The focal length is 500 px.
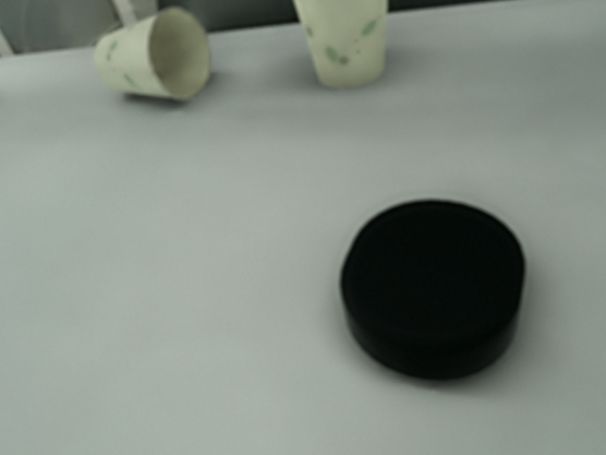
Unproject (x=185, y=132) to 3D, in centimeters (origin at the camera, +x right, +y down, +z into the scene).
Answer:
(-9.2, -7.4, 38.5)

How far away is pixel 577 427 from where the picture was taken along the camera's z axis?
189 millimetres

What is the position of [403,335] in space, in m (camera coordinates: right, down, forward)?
(0.037, 0.040, 0.194)

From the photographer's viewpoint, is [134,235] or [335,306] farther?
[134,235]

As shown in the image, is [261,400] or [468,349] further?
[261,400]

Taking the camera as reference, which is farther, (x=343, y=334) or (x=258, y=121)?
(x=258, y=121)

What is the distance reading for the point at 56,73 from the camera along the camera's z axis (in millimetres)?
531

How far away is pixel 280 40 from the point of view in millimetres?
476

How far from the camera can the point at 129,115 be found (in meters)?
0.42

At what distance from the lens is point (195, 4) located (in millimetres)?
523

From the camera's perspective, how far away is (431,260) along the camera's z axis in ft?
0.71

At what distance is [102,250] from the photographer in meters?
0.30

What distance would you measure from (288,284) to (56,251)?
15.8 cm

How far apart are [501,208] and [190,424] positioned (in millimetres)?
185

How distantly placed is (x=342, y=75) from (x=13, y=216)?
0.862 feet

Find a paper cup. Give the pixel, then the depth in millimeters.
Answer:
[146,67], 385 millimeters

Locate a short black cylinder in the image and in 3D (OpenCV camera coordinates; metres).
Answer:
(469, 277), at (0.065, 0.020, 0.207)

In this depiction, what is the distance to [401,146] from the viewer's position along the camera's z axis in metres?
0.32

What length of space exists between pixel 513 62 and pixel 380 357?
0.864 ft
